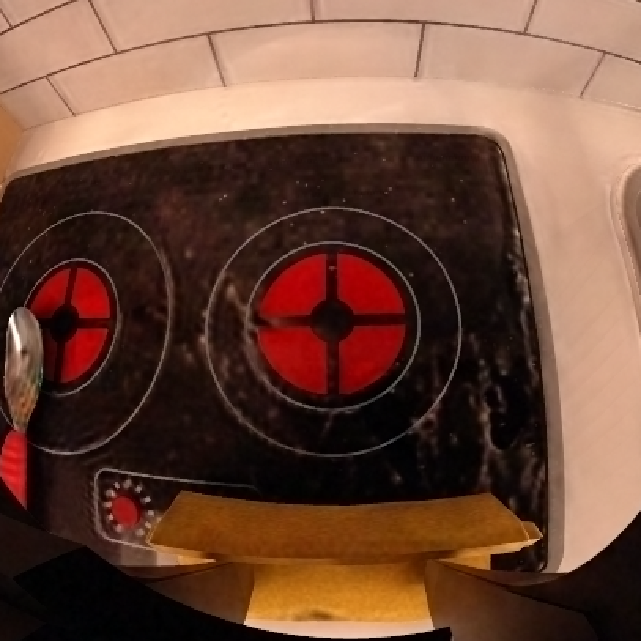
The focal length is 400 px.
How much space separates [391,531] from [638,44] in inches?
9.51

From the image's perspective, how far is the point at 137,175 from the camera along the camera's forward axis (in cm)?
16.4

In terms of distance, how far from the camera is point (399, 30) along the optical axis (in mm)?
145

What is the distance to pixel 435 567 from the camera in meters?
0.096

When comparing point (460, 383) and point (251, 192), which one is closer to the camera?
point (460, 383)

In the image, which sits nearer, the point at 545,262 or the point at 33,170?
the point at 545,262

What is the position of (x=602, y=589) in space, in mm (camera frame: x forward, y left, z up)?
(30, -31, -31)

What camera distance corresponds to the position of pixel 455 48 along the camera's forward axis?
151 mm

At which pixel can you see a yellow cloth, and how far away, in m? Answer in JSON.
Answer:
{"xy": [359, 578], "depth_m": 0.112}

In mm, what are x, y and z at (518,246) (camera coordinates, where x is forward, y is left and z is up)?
(142, -78, 29)

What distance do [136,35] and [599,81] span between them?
242 mm

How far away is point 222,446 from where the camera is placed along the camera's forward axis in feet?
0.431

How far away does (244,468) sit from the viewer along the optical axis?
129mm

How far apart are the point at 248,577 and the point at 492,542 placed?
0.240ft

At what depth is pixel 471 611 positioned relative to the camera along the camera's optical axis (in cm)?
6.5

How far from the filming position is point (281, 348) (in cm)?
13.9

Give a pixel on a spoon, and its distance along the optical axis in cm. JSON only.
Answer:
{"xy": [13, 452], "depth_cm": 12.3}

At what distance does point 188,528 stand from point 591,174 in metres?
0.217

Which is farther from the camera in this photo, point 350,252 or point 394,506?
point 350,252
